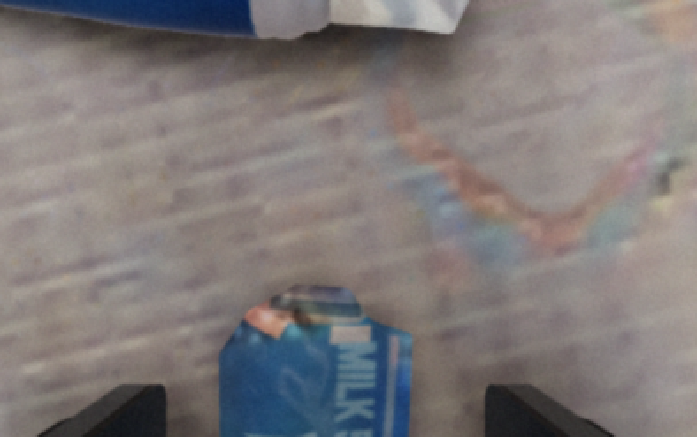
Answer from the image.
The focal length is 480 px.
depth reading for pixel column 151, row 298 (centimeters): 10
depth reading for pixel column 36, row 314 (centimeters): 10
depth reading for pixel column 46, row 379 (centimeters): 10
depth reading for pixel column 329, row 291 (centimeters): 10
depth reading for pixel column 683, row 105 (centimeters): 11
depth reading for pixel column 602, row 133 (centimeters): 10
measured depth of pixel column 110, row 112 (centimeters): 10
